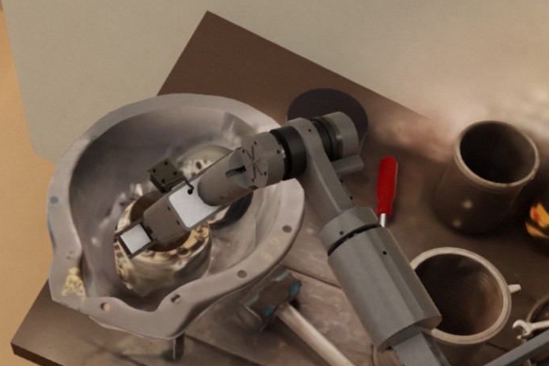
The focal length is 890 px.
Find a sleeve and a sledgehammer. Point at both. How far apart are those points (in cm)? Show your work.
Sleeve: at (493, 168), depth ~ 127.2 cm
Sledgehammer: at (284, 292), depth ~ 116.4 cm
Gap across the image ~ 35.9 cm
Depth gap = 127.2 - 116.4 = 10.8 cm
Straight-line distance = sqrt(gap across the image**2 + depth gap**2) = sqrt(35.9**2 + 10.8**2) = 37.5 cm
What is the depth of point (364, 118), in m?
1.281
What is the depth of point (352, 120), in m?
1.280
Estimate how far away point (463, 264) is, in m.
1.040
